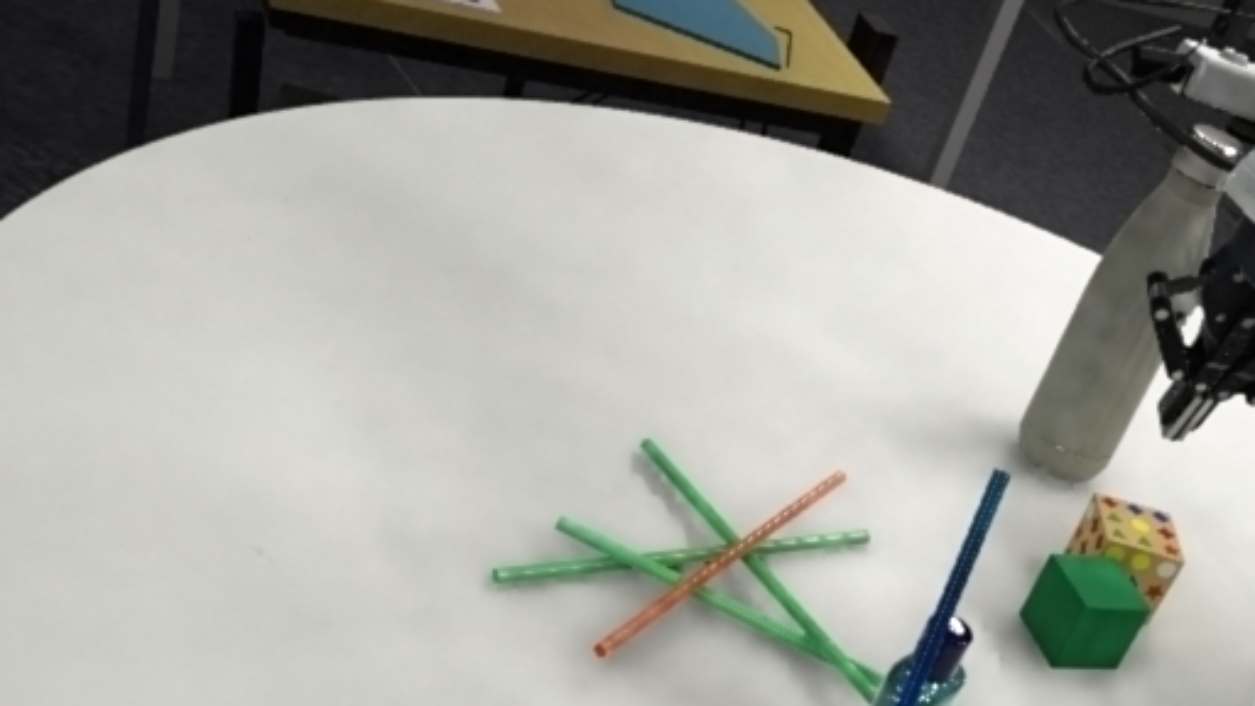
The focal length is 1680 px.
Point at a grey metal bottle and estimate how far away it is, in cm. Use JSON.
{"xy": [1084, 435], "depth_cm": 114.7}
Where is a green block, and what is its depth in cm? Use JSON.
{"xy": [1062, 614], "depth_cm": 98.5}
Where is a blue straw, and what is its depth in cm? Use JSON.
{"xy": [954, 589], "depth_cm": 70.7}
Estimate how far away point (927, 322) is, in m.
1.303
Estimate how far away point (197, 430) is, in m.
0.890
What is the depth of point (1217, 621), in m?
1.104
